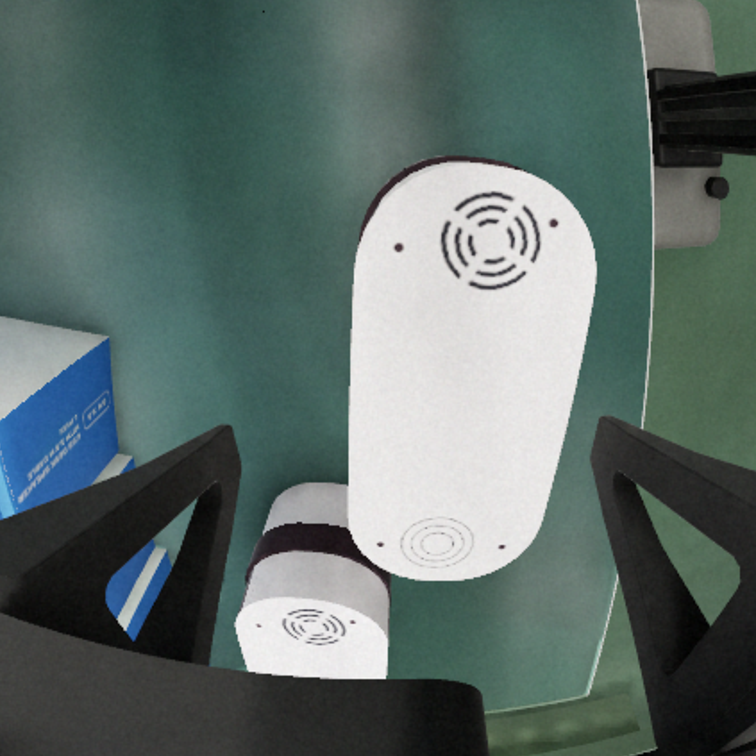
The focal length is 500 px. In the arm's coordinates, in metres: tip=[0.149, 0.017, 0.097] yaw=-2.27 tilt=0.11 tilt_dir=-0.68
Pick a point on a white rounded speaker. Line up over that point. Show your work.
White rounded speaker: at (501, 336)
Where the gripper would land: (412, 361)
Error right in the picture ≈ 0.028 m
Error up in the picture ≈ 0.008 m
Picture right, in the arm's axes = (cos(yaw), sin(yaw)) = (cos(-2.27), sin(-2.27)) = (-0.644, -0.765)
Picture up, in the arm's axes = (-sin(yaw), cos(yaw)) = (0.765, -0.644)
Move = error right × picture right + error up × picture up = 0.028 × (-0.644, -0.765) + 0.008 × (0.765, -0.644) = (-0.012, -0.027) m
Goal = tip + move = (0.149, 0.017) + (-0.012, -0.027) = (0.137, -0.010) m
Length of the move = √((-0.012)² + (-0.027)²) = 0.030 m
Lined up to begin with (within 0.02 m)? 0.030 ≥ 0.02, so no
